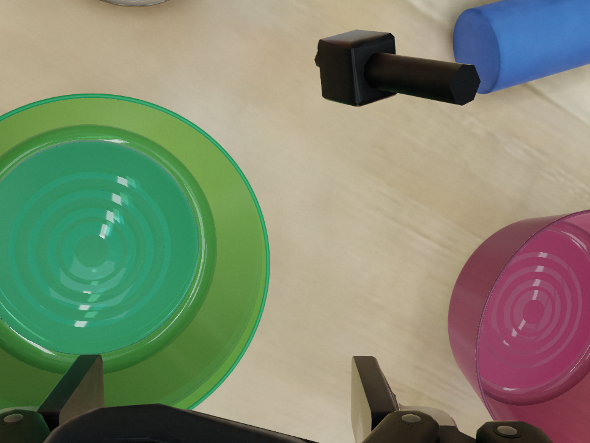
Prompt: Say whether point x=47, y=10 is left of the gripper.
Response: Yep

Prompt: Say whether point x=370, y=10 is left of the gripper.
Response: Nope

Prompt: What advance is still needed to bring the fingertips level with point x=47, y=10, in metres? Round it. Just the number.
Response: 0.10

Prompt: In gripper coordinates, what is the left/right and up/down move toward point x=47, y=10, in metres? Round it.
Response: left by 0.08, up by 0.12

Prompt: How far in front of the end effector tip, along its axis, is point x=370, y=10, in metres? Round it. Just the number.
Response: 0.14

